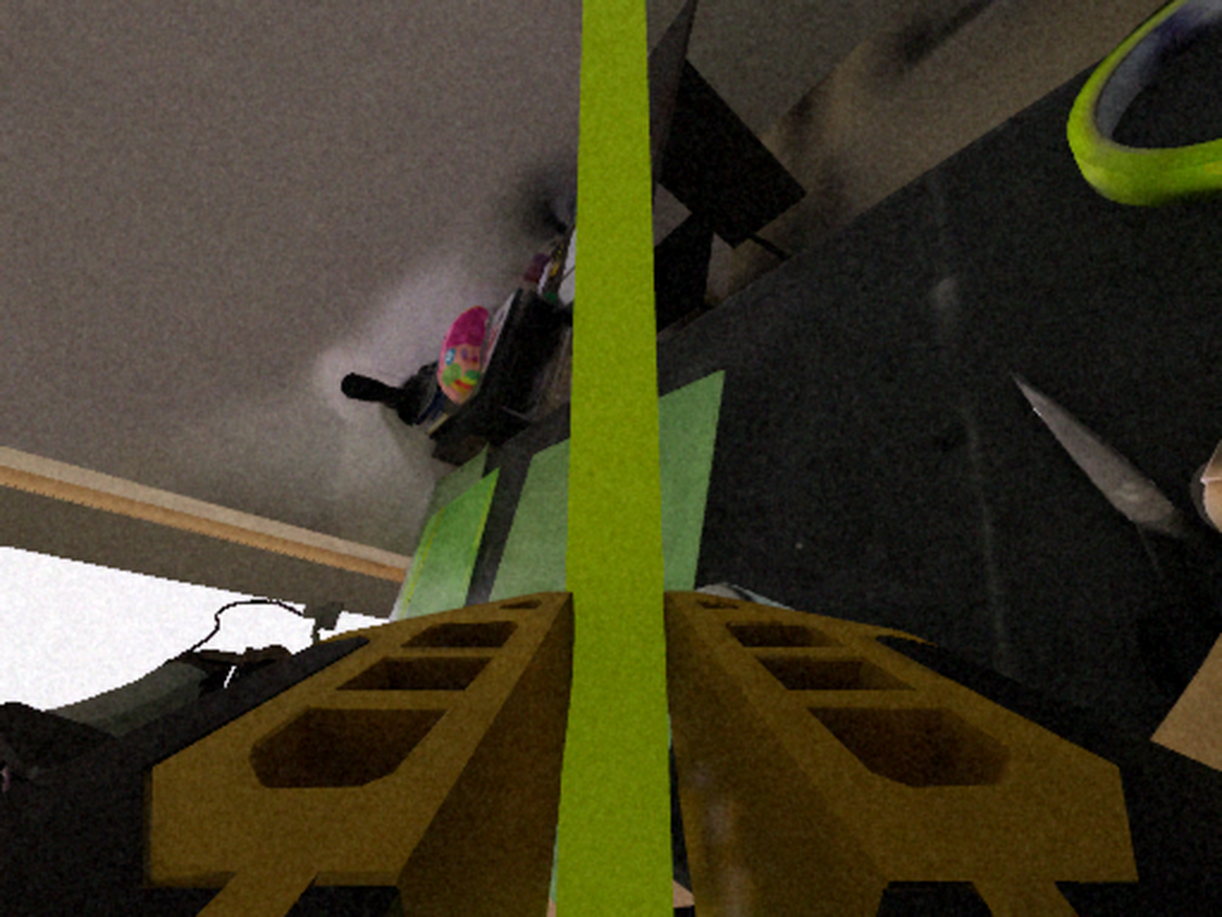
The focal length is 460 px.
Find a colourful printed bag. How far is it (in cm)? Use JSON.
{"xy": [464, 345], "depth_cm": 81.4}
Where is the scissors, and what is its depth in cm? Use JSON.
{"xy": [1082, 445], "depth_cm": 16.2}
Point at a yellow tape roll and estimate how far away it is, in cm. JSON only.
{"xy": [1106, 89], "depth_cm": 18.9}
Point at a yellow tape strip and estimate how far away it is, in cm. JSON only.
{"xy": [624, 409], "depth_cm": 9.4}
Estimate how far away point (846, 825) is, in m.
0.023
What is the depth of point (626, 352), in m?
0.097
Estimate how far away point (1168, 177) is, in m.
0.163
